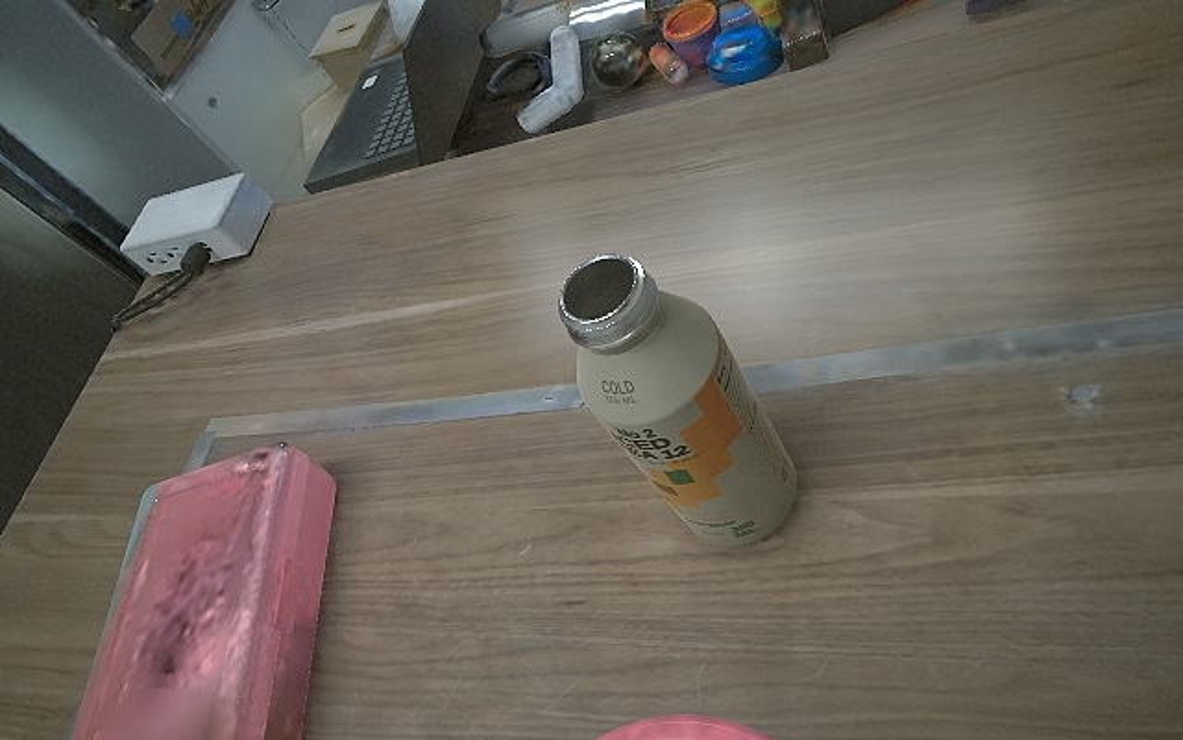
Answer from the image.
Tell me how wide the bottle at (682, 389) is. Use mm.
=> 62
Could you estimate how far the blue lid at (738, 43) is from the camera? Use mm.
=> 834
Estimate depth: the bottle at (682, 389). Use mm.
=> 343
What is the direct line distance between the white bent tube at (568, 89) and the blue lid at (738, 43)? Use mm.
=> 177
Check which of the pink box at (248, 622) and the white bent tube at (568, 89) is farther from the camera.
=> white bent tube
